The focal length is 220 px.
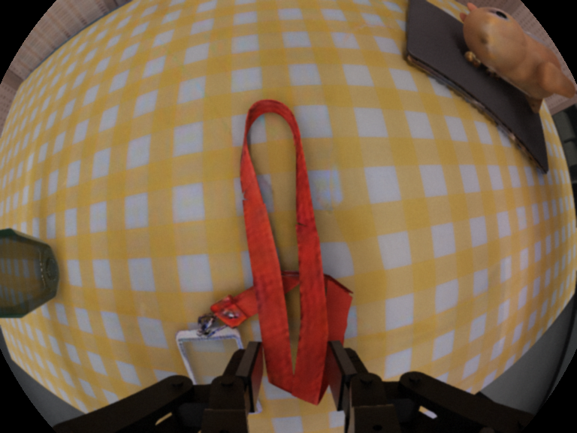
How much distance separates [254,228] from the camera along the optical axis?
0.136 meters

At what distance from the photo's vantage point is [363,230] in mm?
160

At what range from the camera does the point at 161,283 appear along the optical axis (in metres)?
0.153

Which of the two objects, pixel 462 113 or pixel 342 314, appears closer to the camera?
pixel 342 314

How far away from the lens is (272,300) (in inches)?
4.23

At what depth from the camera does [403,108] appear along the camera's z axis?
0.172 meters

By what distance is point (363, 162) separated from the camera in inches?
6.51

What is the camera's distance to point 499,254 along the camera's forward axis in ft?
0.529

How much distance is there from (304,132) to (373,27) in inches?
7.45

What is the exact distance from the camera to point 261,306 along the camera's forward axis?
10.8 cm

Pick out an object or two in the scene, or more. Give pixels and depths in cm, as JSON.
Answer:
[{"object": "orange plush animal", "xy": [475, 55], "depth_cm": 15.4}, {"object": "red lanyard", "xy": [219, 344], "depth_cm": 14.8}]

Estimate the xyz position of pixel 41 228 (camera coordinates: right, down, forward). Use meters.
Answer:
(-0.322, 0.016, 0.152)

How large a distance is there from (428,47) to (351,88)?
0.435ft

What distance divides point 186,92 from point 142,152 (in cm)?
7.0

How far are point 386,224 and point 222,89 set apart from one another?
0.603 ft

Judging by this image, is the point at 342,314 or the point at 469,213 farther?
the point at 469,213

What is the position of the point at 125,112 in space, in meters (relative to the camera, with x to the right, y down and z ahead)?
(-0.171, -0.109, 0.167)
